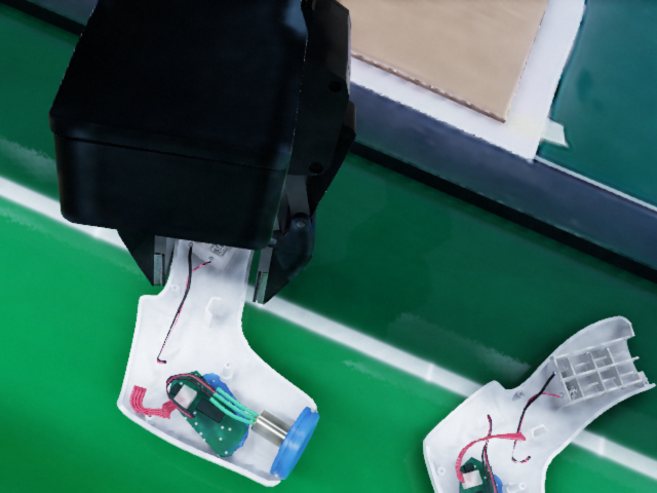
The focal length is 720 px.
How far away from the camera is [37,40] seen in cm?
42.4

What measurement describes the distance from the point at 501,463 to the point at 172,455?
0.16m

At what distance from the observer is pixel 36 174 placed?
0.39 m

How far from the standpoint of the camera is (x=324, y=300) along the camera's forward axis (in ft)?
1.25

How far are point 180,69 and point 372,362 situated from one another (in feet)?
0.82

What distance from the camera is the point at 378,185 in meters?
0.42

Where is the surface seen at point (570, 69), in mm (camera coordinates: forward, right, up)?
(460, 154, 113)

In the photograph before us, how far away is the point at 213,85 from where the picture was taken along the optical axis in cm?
14.5

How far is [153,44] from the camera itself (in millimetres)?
150

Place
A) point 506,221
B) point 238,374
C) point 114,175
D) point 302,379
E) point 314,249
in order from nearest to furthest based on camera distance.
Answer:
point 114,175 → point 238,374 → point 302,379 → point 314,249 → point 506,221

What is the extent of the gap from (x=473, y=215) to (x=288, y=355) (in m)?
0.14

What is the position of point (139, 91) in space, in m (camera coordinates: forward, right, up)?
(0.140, -0.037, 0.030)

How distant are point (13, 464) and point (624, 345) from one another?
311mm

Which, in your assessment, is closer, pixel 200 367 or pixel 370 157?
pixel 200 367

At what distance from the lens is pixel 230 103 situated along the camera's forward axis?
0.14m

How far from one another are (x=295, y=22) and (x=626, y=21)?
396mm

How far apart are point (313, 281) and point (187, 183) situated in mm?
246

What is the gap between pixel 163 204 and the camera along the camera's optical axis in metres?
0.15

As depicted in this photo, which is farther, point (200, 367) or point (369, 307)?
point (369, 307)

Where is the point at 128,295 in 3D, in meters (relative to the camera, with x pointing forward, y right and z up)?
(0.366, -0.101, -0.025)

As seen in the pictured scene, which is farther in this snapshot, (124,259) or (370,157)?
(370,157)

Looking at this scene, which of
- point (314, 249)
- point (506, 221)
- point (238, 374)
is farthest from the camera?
point (506, 221)

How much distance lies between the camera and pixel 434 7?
1.495 ft
